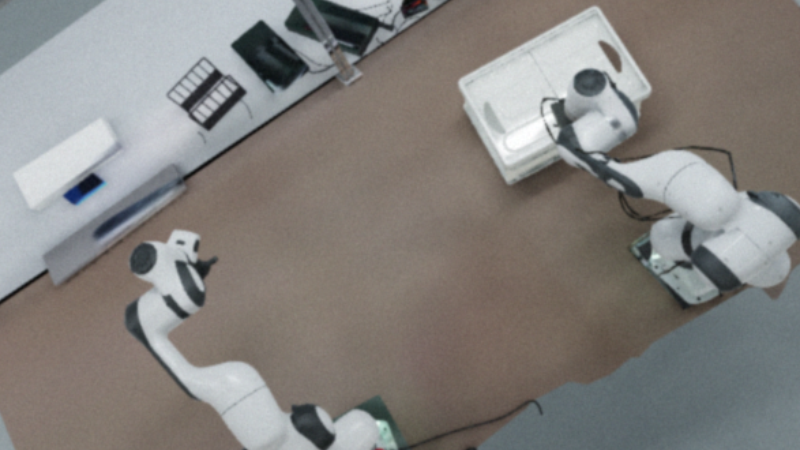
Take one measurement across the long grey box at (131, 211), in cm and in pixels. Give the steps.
Physical size ≈ 55.1 cm
Opposite edges: (49, 271), (181, 176)
Size in the image = √((181 − 49)² + (271 − 176)²) = 163 px
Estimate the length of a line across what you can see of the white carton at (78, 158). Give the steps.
Physical size ≈ 38.2 cm
Opposite edges: (23, 193), (115, 135)
Size in the image = √((115 − 23)² + (193 − 135)²) = 109 px
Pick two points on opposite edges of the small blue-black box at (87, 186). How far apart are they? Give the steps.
Physical size ≈ 13.7 cm
Opposite edges: (69, 201), (100, 177)
Size in the image = √((100 − 69)² + (201 − 177)²) = 39 px
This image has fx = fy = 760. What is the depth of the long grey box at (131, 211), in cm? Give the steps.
Distance = focal length × physical size ÷ size in the image = 760 × 55.1 ÷ 163 = 256.9 cm
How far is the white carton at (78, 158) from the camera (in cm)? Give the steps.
Distance = focal length × physical size ÷ size in the image = 760 × 38.2 ÷ 109 = 266.3 cm
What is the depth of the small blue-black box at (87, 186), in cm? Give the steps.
Distance = focal length × physical size ÷ size in the image = 760 × 13.7 ÷ 39 = 267.0 cm
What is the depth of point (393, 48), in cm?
242.0
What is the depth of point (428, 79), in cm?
237.8
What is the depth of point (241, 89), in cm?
249.0
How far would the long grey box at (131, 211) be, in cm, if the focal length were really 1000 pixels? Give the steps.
Distance = focal length × physical size ÷ size in the image = 1000 × 55.1 ÷ 163 = 338.0 cm
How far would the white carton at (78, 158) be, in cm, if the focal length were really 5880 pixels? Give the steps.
Distance = focal length × physical size ÷ size in the image = 5880 × 38.2 ÷ 109 = 2060.7 cm
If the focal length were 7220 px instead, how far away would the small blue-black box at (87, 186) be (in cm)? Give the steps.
Distance = focal length × physical size ÷ size in the image = 7220 × 13.7 ÷ 39 = 2536.3 cm
